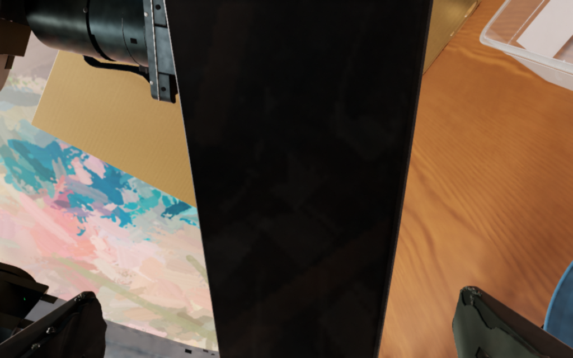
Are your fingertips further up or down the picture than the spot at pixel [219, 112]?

down

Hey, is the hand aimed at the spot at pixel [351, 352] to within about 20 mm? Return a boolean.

false

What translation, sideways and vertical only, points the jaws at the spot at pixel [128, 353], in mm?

left 122; down 209

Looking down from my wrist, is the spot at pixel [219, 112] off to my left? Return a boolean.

true

